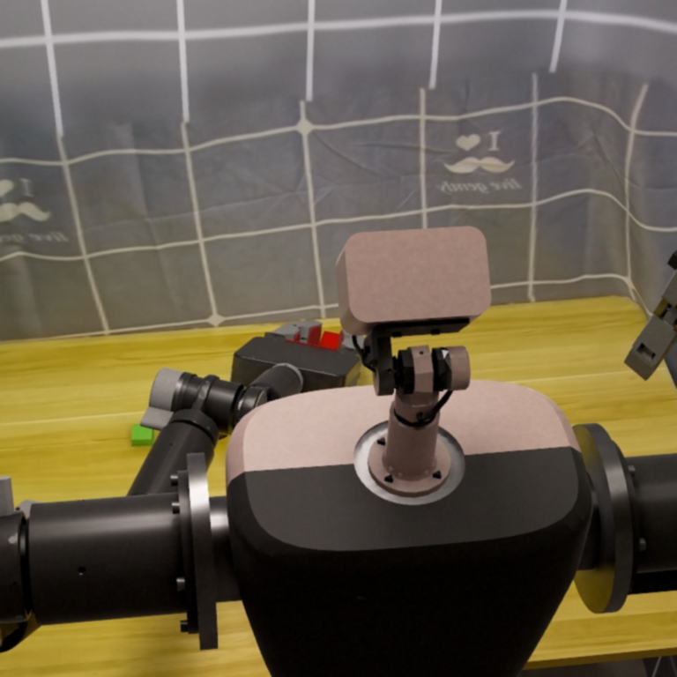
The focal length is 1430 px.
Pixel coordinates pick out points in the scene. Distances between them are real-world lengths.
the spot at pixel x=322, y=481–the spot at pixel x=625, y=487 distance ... 10 inches
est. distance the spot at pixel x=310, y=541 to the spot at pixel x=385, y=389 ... 5 inches
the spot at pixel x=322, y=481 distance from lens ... 45 inches
